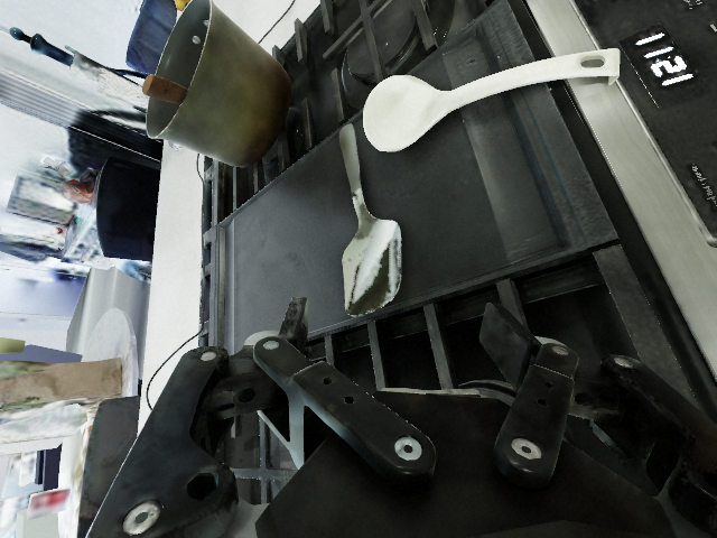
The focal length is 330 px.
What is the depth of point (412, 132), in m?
0.309
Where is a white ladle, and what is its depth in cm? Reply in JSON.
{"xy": [402, 111], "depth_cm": 32.2}
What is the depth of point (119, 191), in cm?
116.7
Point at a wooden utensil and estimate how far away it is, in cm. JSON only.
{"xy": [163, 92], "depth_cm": 34.6}
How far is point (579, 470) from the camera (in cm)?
7.4
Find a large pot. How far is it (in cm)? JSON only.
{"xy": [214, 107], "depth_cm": 39.5}
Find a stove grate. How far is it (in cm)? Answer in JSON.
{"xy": [379, 63], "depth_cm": 35.8}
